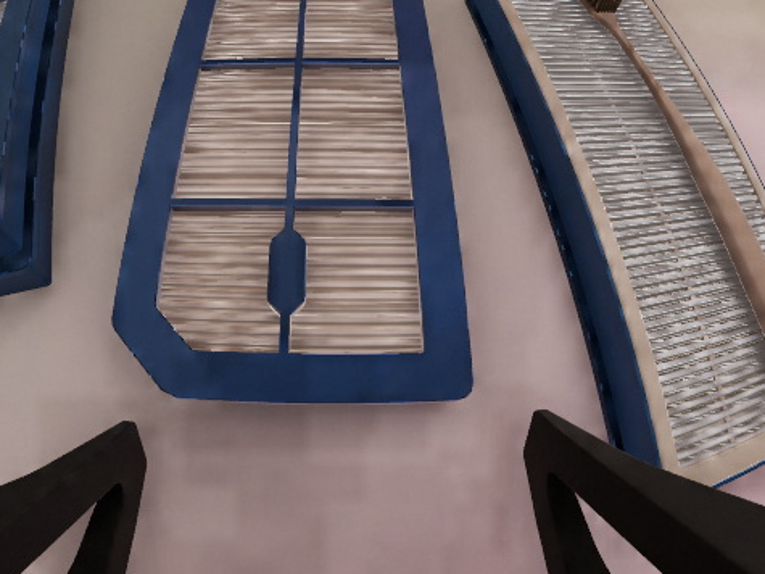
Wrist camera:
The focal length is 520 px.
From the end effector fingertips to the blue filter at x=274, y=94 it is 103 mm.
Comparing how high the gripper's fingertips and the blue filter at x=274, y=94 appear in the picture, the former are lower.
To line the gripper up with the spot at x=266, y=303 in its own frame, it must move 22 mm up.
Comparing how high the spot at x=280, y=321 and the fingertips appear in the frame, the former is higher.
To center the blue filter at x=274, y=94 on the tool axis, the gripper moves 18 mm to the left and 66 mm up.
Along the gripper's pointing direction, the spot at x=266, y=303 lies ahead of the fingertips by 26 mm.
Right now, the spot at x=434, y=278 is 46 mm from the gripper tips.
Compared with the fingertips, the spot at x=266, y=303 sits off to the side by 16 mm to the left.
